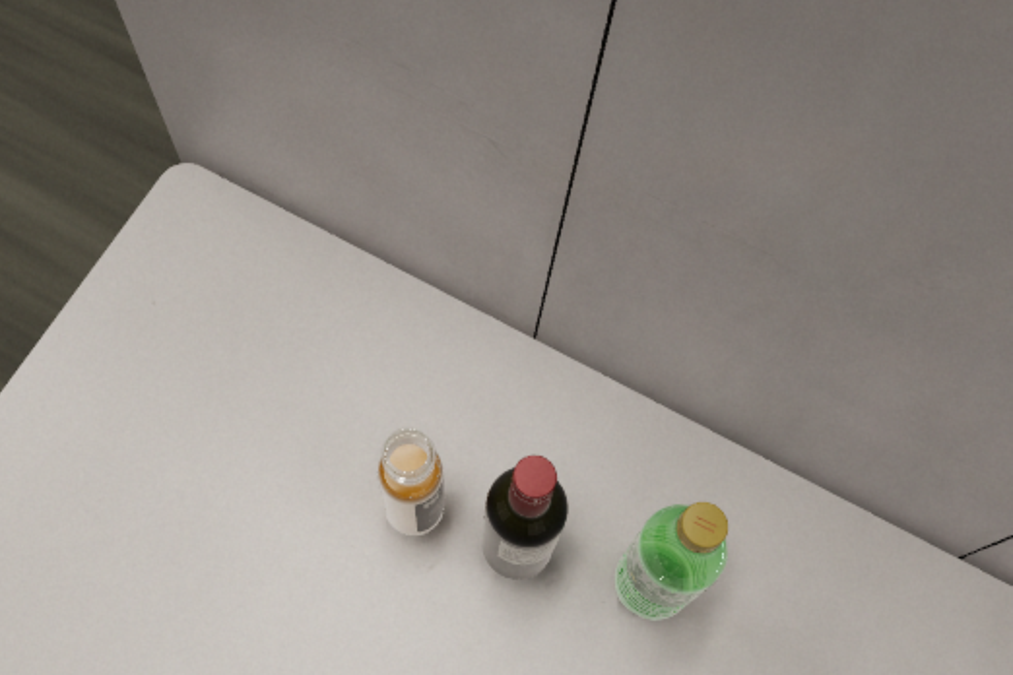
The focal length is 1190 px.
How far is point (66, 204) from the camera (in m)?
2.02
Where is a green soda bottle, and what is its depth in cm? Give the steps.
Location: (658, 559)
Edges: (642, 527), (704, 589)
Size in the image = sqrt((704 - 642)^2 + (589 - 527)^2) = 88 px
True size ≈ 5.8 cm
Distance = focal length * true size / size in the image = 1190 * 5.8 / 88 = 78.4 cm
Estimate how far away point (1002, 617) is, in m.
0.97
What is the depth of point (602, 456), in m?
1.04
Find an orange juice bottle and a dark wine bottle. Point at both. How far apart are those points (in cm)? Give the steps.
Orange juice bottle: pixel (414, 505), depth ≈ 91.0 cm
Dark wine bottle: pixel (513, 505), depth ≈ 84.1 cm
Gap across the image ≈ 7.0 cm
Depth gap = 91.0 - 84.1 = 6.9 cm
Straight-line distance = sqrt(gap across the image^2 + depth gap^2) = sqrt(7.0^2 + 6.9^2) = 9.8 cm
